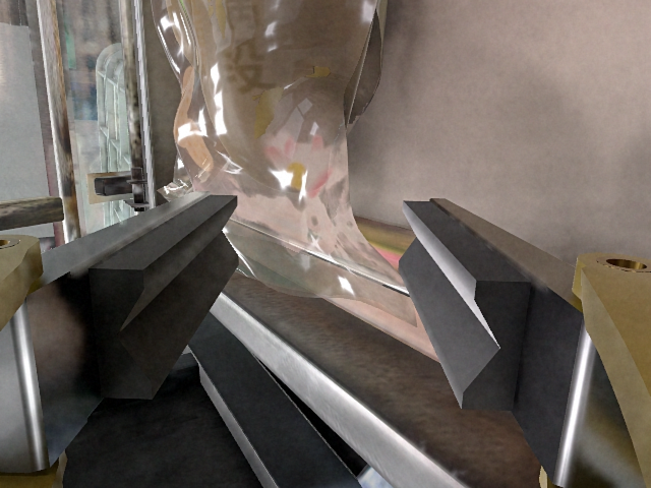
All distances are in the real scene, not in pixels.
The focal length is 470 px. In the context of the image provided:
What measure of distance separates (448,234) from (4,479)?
0.252 feet

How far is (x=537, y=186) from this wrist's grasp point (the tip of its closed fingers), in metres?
0.067

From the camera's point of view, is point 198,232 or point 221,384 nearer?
point 198,232

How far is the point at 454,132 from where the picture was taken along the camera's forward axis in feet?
0.539

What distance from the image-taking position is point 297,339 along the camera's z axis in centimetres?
19.4

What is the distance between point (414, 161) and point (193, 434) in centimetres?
20.0

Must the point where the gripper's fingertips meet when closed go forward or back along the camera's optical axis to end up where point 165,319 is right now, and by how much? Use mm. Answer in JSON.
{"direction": "back", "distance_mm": 53}

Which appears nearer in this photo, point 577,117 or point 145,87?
point 577,117

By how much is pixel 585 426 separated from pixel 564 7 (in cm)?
11.8

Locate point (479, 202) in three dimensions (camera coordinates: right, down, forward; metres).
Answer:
(0.052, -0.014, 0.158)

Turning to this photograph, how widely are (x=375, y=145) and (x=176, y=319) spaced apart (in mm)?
139

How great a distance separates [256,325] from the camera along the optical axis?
0.216 metres

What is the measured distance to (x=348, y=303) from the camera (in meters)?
0.184

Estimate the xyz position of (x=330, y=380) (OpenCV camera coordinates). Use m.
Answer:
(0.002, 0.048, 0.165)

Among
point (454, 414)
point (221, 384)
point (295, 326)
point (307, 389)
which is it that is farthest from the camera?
point (221, 384)

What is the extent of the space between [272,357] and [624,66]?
0.162 meters

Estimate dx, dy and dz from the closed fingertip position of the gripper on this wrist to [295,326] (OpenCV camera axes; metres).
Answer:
(-0.012, 0.040, 0.073)

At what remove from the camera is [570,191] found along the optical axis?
13.1 cm

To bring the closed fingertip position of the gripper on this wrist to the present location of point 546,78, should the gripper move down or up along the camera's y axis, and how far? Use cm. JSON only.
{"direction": "up", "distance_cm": 4.4}

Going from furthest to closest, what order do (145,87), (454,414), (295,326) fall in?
(145,87)
(295,326)
(454,414)

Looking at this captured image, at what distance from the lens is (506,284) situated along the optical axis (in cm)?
6.4

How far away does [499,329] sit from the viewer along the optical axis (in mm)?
66

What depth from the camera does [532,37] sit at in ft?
0.446

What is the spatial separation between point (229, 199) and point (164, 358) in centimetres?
5.6

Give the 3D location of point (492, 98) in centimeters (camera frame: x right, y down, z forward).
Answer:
(5.3, -4.7, 14.9)

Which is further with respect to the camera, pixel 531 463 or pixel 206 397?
pixel 206 397

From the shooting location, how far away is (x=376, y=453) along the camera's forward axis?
5.70 inches
